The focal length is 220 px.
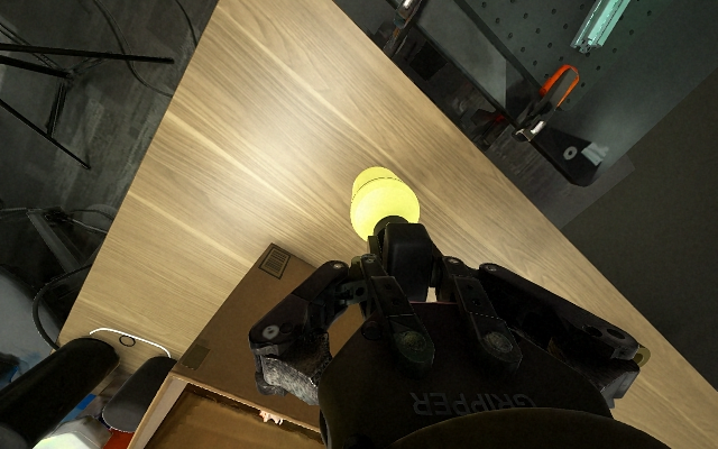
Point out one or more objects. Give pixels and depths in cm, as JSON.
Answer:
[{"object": "black cylinder", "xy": [72, 373], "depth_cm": 43.1}]

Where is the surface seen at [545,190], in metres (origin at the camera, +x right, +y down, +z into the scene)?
(0.960, -0.176, 1.142)

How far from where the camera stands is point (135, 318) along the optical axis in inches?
18.87

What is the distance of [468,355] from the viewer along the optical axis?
0.236 feet

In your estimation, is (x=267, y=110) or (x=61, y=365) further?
(x=61, y=365)

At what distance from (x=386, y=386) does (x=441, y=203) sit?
0.400 metres

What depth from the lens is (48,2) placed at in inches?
31.91

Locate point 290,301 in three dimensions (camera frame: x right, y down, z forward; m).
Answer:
(-0.028, 0.031, 0.091)

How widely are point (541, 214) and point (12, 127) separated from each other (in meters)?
1.932

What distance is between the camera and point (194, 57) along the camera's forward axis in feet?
1.077

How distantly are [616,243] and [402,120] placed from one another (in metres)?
1.689

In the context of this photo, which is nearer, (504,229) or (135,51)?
(504,229)

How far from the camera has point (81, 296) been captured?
456 millimetres

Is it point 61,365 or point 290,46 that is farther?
point 61,365

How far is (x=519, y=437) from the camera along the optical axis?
0.104ft

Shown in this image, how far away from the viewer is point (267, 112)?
0.357 m

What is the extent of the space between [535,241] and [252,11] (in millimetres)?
633

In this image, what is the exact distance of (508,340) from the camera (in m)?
0.068
